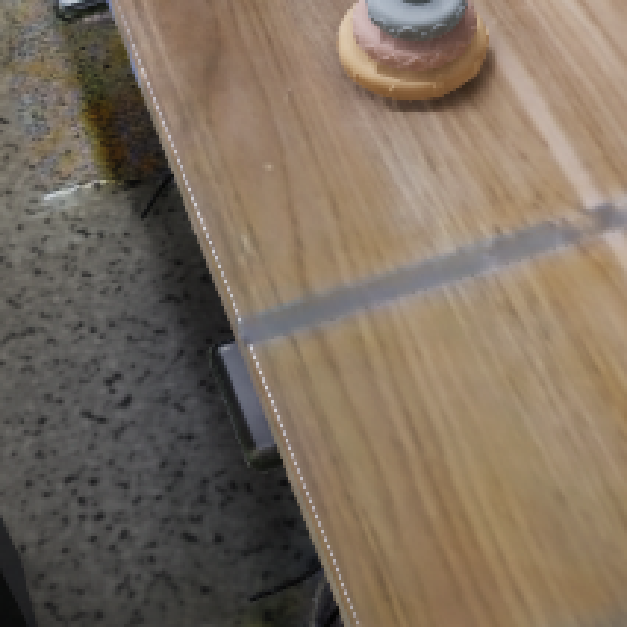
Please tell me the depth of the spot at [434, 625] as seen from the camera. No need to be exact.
0.7m.

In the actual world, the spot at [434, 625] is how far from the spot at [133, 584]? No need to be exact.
1.0m.

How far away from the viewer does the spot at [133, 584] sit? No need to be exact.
1.7m.

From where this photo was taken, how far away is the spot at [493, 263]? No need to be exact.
0.8m.

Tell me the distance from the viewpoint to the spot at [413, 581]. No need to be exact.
0.7m.

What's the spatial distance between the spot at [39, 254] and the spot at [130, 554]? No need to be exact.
0.5m.

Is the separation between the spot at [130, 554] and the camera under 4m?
Yes.

